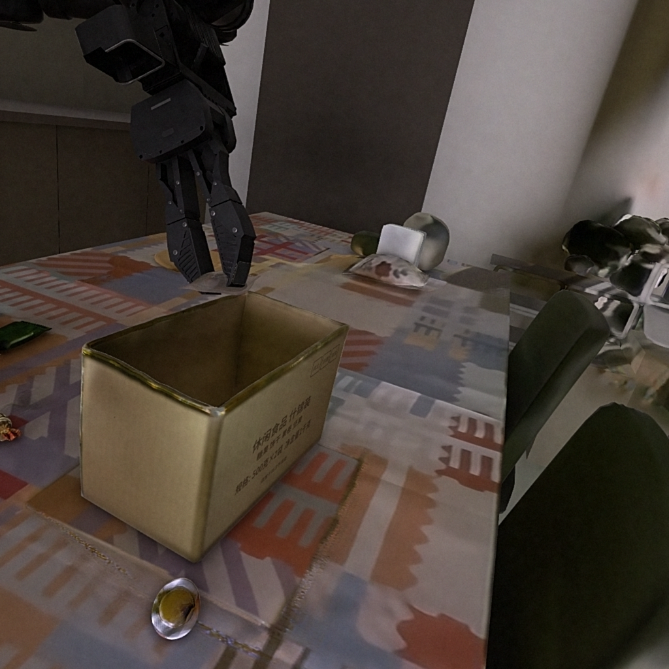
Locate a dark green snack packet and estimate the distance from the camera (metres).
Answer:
(21, 333), 0.683 metres

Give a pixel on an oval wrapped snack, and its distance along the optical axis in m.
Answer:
(171, 616), 0.360 m

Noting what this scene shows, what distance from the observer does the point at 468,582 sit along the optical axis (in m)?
0.45

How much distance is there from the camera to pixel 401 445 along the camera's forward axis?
63.4 cm

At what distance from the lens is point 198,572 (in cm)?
40.9

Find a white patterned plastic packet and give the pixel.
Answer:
[384,265]

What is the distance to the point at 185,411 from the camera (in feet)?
1.20

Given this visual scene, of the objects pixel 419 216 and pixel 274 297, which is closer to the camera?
pixel 274 297

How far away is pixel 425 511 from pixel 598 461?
0.23 meters

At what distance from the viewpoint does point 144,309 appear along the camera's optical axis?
0.87 m

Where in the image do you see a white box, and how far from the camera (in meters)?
[407,248], 1.323 meters

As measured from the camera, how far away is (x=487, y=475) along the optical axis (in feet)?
2.00

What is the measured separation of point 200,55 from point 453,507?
0.52 meters

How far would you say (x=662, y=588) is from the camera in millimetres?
358

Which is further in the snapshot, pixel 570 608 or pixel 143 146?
pixel 570 608

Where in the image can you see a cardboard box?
[161,448]

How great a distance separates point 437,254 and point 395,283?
0.25 meters

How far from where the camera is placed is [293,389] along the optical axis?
0.47m

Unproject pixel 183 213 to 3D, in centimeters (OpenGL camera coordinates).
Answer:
(-14.1, 11.4, -47.0)

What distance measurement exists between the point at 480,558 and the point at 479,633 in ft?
0.27

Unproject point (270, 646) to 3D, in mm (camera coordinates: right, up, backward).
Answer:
(-47, -227, -364)

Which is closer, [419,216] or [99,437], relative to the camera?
[99,437]
